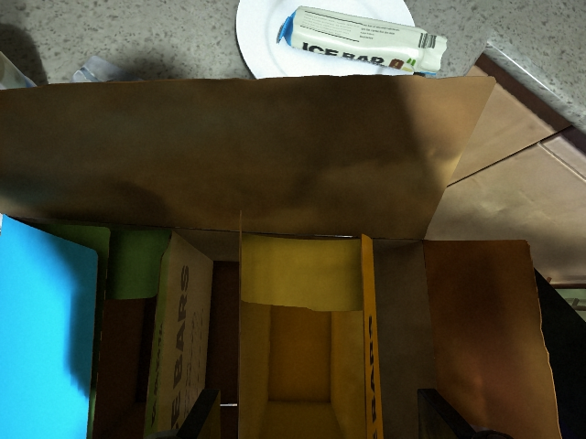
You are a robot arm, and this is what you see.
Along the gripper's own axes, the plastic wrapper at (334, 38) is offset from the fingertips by 0.037 m right, 0.297 m up and 0.235 m forward.
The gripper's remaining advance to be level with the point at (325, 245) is 0.025 m.
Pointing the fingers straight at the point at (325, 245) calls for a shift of 0.006 m right and 0.066 m up.
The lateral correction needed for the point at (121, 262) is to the left.
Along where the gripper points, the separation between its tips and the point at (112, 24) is 0.236 m.
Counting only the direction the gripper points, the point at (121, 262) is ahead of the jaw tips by 0.011 m.
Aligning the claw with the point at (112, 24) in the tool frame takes 0.215 m left and 0.315 m up.
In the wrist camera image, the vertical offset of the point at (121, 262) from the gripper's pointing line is 0.058 m up.
